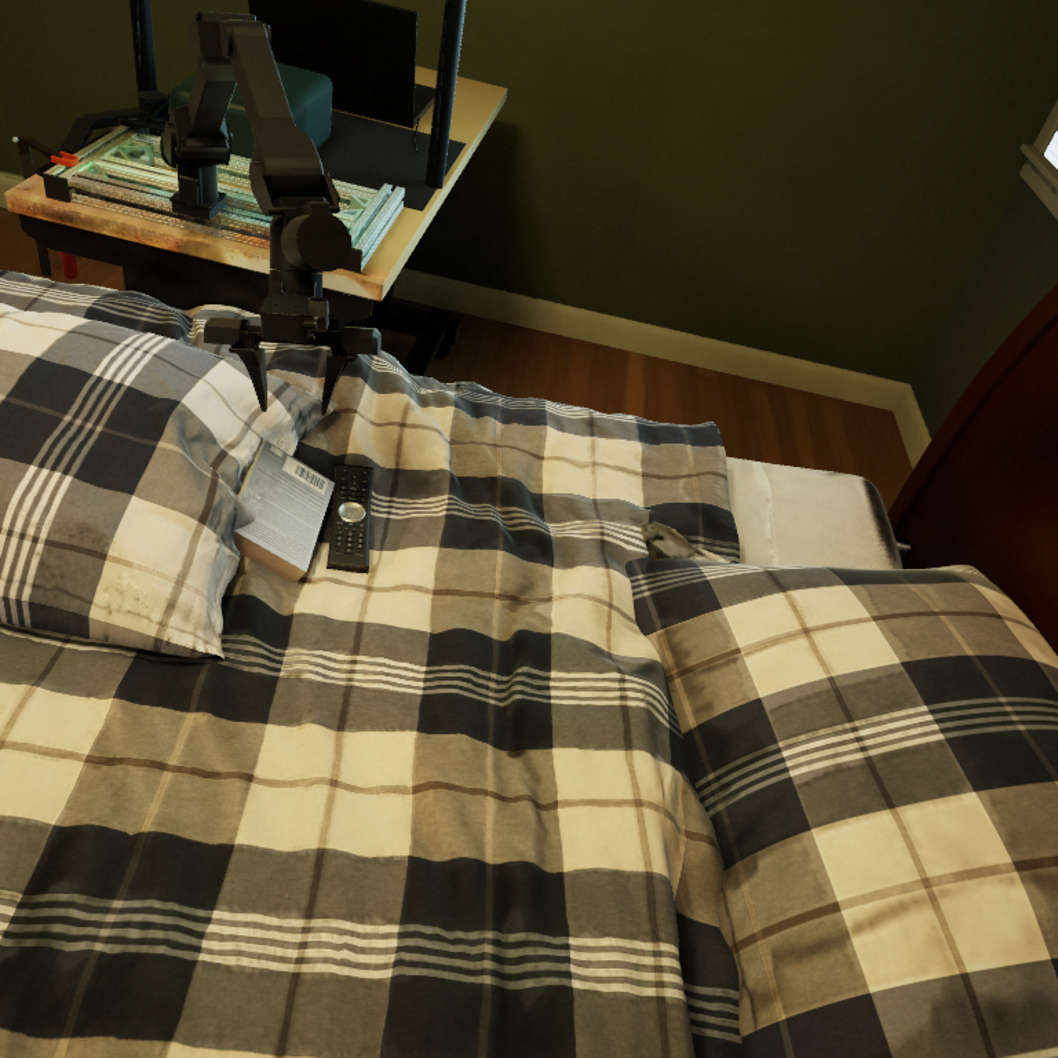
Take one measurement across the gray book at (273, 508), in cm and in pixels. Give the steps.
Actual size: about 10.4 cm
Edge pixels: (239, 491), (317, 531)
Size in the image = sqrt((317 - 239)^2 + (531 - 491)^2) = 88 px
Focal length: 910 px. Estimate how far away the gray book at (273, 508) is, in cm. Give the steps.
Distance = focal length * actual size / size in the image = 910 * 10.4 / 88 = 107.5 cm
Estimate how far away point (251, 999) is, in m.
0.681
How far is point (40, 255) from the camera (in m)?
1.572
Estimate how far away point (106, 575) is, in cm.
89.5
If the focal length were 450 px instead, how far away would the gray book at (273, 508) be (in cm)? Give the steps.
Distance = focal length * actual size / size in the image = 450 * 10.4 / 88 = 53.2 cm
